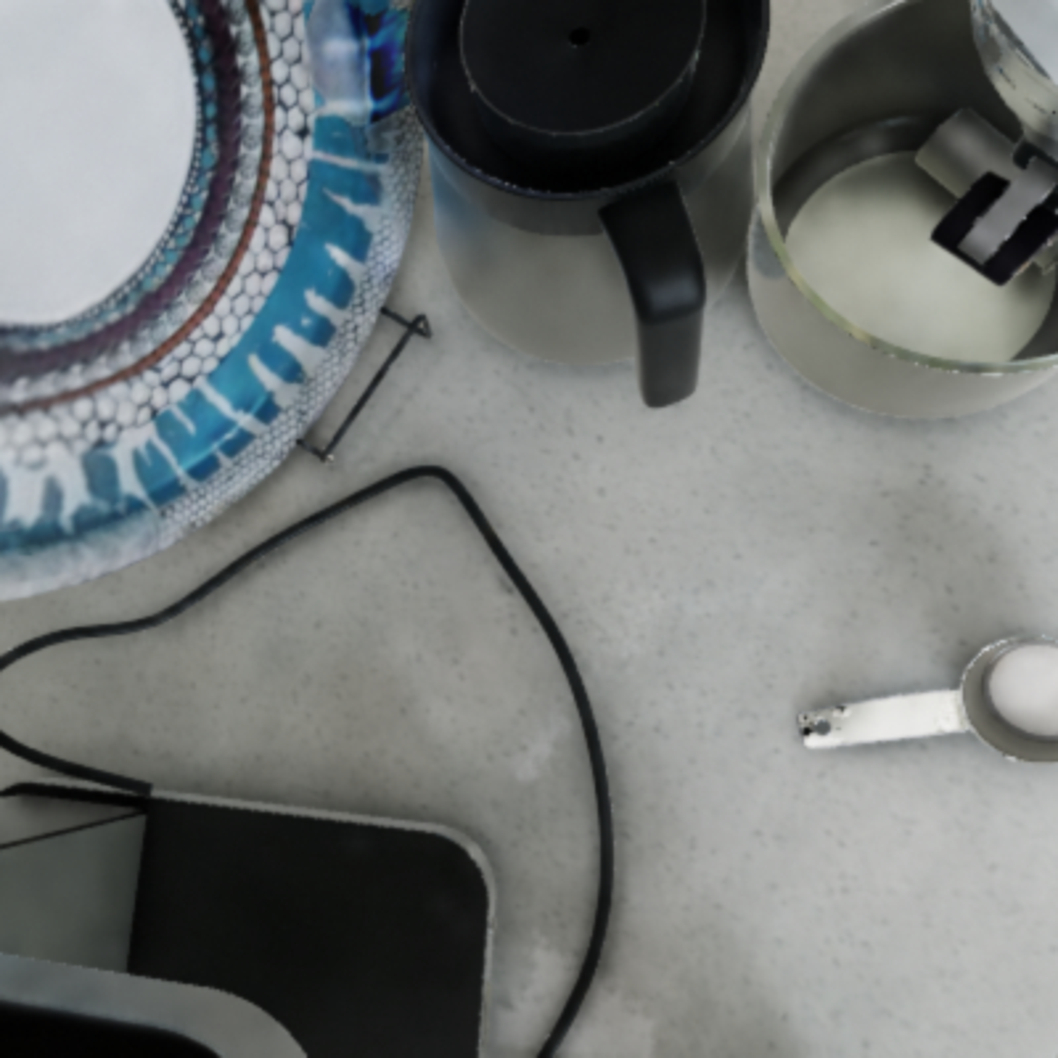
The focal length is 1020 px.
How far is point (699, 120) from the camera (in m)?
0.390
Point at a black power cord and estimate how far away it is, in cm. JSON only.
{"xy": [136, 786], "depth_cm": 50.0}
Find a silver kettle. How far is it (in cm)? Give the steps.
Position in the image: (620, 297)
Edge pixels: (434, 204), (753, 204)
Size in pixels = 753 - 434 = 319 px
Real size ≈ 14.3 cm
Depth = focal length · real size / size in pixels = 1020 · 14.3 / 319 = 45.7 cm
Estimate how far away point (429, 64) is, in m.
0.413
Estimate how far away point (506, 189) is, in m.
0.374
